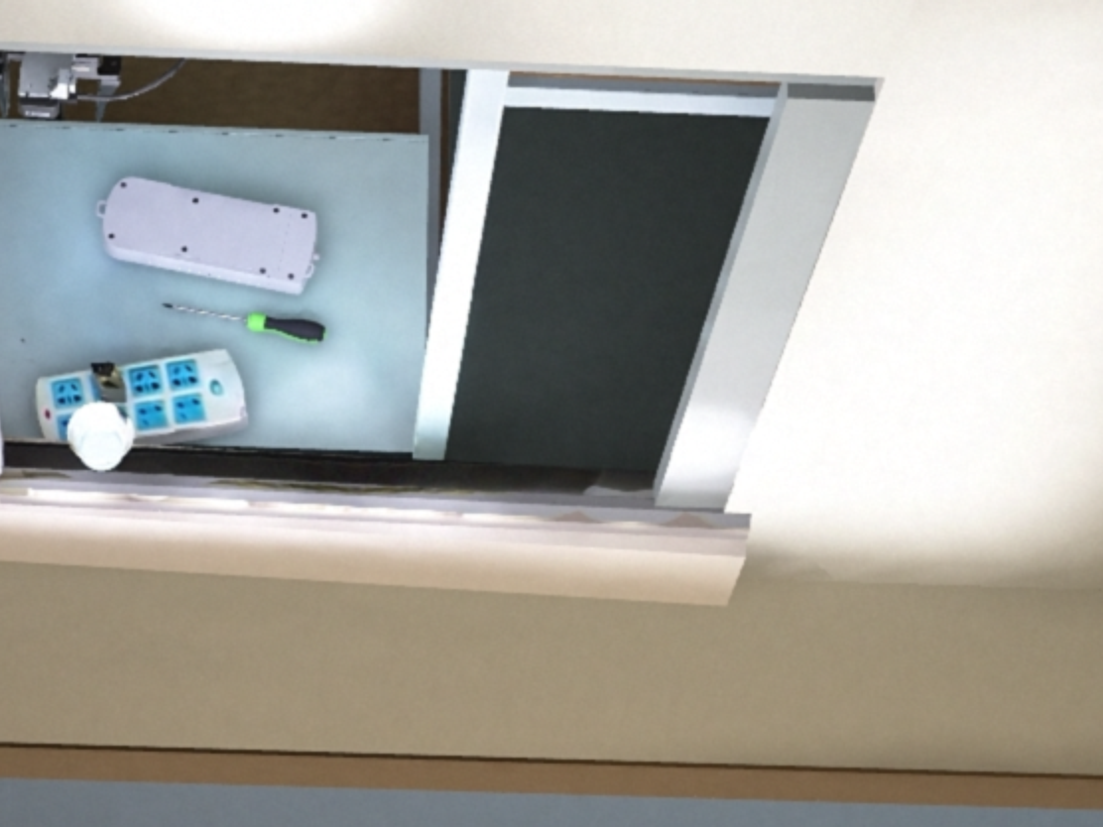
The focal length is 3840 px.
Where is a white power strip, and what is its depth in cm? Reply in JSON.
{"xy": [233, 254], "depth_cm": 440.3}
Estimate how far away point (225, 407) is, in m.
4.336
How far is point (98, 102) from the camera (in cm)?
411.5
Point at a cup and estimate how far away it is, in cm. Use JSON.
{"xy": [96, 435], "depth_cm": 420.2}
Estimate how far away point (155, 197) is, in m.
4.423
